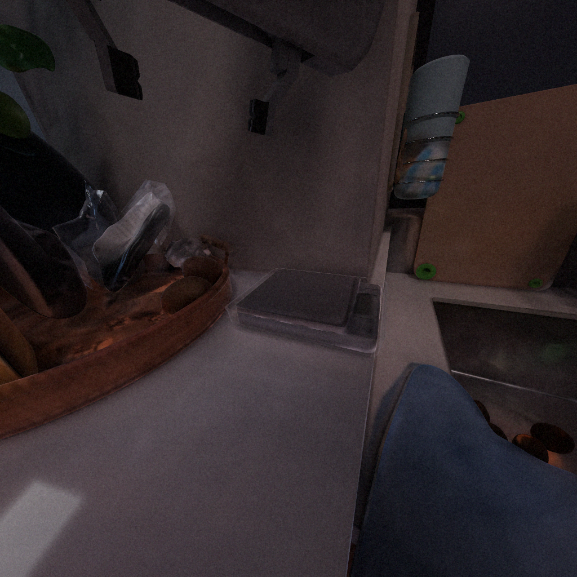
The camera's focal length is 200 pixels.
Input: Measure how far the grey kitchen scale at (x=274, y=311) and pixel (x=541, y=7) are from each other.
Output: 97.8 centimeters
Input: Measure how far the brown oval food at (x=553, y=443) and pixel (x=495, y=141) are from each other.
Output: 58.6 centimeters
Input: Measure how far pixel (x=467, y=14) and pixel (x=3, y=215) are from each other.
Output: 103.0 centimeters
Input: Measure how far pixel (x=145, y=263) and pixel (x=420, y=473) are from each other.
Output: 44.8 centimeters
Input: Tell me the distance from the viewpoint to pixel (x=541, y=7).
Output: 47.8 centimeters
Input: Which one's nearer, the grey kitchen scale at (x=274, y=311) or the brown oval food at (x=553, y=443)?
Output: The grey kitchen scale
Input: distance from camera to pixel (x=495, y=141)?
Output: 41.9 centimeters
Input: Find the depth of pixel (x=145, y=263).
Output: 33.9 centimeters
